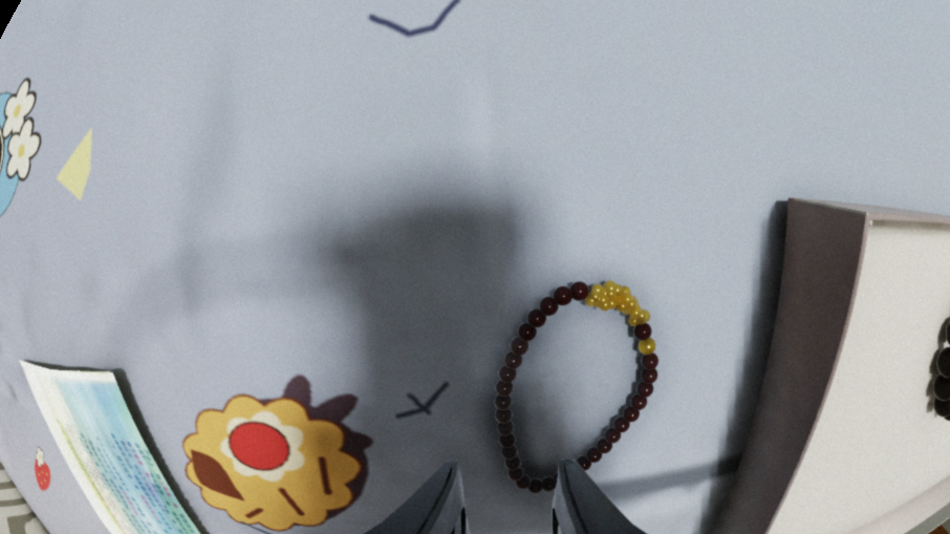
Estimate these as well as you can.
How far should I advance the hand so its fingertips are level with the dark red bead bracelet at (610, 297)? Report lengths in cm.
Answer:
Roughly 2.9 cm.
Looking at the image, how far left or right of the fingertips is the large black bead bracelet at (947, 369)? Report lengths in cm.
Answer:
Roughly 21.0 cm to the right.
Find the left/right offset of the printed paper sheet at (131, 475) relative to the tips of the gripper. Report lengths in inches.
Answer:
Something like 7.9 in to the left.
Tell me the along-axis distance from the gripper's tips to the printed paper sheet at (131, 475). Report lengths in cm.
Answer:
About 1.5 cm along the axis.
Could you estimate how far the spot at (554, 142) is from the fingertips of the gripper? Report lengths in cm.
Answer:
Looks like 9.0 cm.
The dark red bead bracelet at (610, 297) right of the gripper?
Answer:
Yes.
